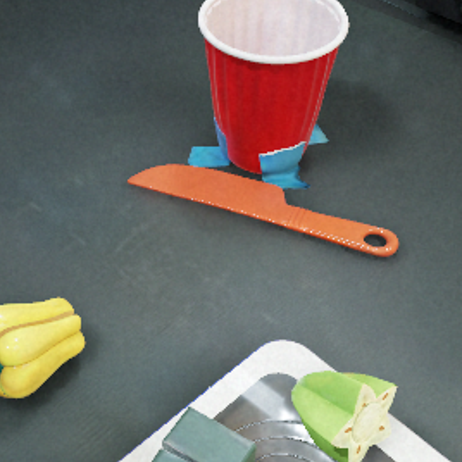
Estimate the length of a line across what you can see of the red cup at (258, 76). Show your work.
Actual span ≈ 8.4 cm
Opposite edges: (210, 84), (332, 64)
Apparent span = sqrt((332 - 210)^2 + (84 - 64)^2) = 124 px
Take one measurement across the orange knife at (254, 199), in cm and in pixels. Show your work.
Actual span ≈ 19.0 cm
Opposite edges: (149, 168), (397, 241)
Apparent span = sqrt((397 - 149)^2 + (241 - 168)^2) = 259 px
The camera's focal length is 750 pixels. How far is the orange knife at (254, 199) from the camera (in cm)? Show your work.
Distance from the camera = focal length * actual span / apparent span = 750 * 19.0 / 259 = 55.0 cm
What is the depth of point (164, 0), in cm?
73.3
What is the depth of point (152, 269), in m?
0.50
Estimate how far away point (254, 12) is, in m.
0.55
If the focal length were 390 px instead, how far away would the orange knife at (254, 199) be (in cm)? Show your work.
Distance from the camera = focal length * actual span / apparent span = 390 * 19.0 / 259 = 28.6 cm
